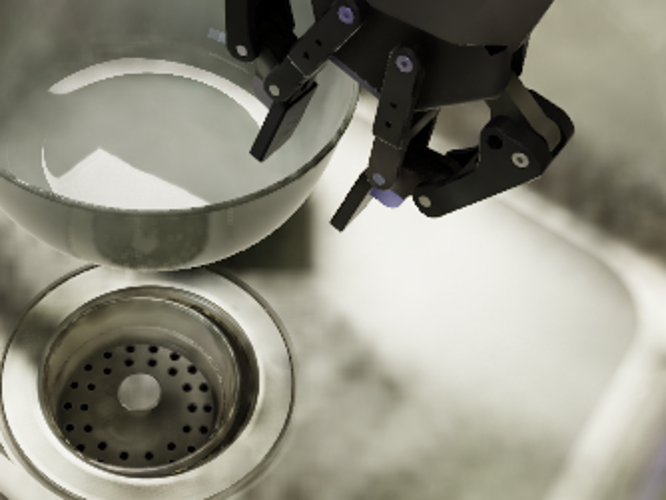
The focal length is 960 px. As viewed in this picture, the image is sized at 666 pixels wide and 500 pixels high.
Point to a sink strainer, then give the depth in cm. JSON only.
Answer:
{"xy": [112, 385], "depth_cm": 40.8}

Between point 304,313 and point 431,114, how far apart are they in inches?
4.46

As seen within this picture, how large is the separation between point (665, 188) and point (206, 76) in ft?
0.754

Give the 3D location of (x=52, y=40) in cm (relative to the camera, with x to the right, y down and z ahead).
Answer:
(-13.6, -10.2, 45.8)

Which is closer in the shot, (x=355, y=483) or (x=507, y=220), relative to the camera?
(x=355, y=483)

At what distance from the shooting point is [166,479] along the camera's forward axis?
360 mm

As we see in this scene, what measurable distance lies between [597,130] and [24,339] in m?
0.281

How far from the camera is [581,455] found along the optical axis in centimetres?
39.2

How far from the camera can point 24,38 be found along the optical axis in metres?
0.445

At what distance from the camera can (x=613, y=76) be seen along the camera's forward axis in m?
0.448

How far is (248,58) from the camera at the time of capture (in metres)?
0.354

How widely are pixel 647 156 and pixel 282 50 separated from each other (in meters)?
0.200

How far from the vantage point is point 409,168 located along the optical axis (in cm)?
35.0

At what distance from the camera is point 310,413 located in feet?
1.266

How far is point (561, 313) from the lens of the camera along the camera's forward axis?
0.437 m

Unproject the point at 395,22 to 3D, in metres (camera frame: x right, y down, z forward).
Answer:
(0.020, -0.073, 0.308)
